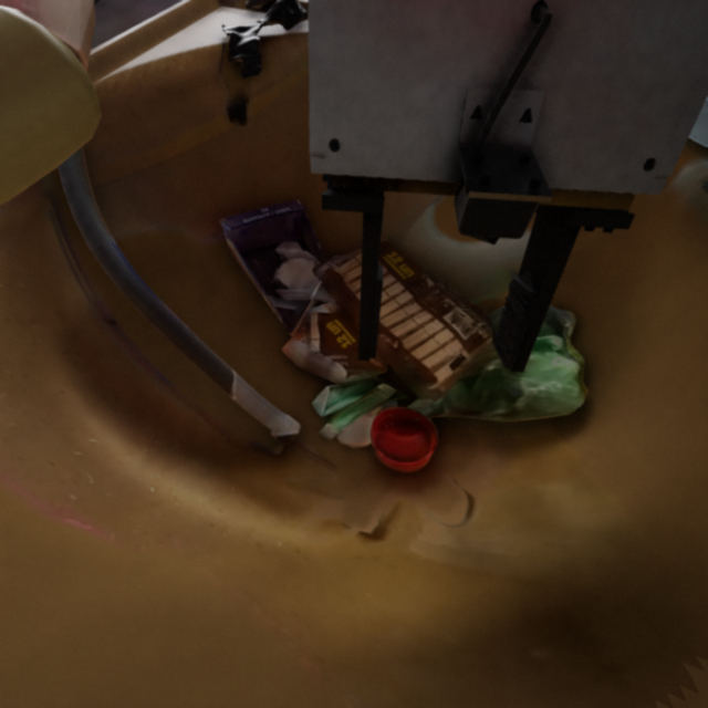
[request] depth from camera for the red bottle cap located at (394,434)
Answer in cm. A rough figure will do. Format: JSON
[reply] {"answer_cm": 29}
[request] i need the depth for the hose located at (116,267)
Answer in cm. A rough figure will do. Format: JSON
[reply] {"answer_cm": 23}
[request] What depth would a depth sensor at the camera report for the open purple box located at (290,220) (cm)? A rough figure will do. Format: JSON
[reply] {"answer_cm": 34}
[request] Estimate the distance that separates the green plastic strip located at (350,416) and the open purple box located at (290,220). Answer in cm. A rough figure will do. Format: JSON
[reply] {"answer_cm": 20}
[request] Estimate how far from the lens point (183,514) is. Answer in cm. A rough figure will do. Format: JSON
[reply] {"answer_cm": 20}
